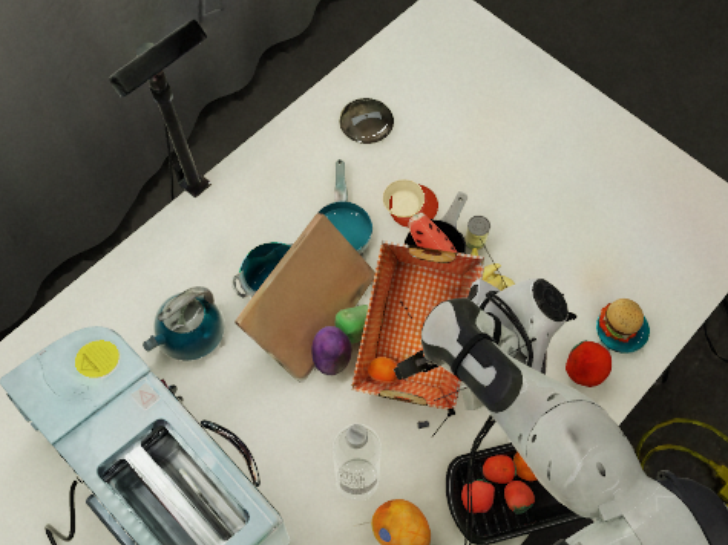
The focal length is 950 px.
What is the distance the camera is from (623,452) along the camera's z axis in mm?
975

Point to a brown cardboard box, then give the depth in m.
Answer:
(331, 279), 1.716 m

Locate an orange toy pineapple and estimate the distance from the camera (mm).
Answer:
(402, 521), 1512 mm

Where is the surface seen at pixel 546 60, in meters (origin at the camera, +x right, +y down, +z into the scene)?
(0.392, -0.457, 2.014)

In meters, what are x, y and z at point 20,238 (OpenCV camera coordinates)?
(-0.822, -0.083, 2.362)

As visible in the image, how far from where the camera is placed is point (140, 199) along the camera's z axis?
8.964 ft

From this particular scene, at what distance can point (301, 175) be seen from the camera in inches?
74.17

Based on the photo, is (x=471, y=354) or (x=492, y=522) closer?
(x=471, y=354)

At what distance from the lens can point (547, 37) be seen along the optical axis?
118.29 inches

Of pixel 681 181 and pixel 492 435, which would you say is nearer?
pixel 492 435

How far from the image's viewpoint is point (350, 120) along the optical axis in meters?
1.927

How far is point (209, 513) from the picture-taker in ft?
4.943

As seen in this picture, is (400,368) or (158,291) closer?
(400,368)

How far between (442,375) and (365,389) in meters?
0.155

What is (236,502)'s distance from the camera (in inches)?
56.22

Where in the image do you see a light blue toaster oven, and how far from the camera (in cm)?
(81, 374), 148.4 cm

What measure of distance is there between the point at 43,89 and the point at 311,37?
43.95 inches

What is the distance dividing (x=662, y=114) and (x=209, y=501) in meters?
1.991

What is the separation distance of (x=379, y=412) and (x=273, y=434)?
186 mm

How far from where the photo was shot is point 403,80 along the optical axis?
198.6 cm

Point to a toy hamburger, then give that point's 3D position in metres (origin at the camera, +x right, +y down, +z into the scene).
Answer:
[621,326], at (0.465, 0.099, 1.685)
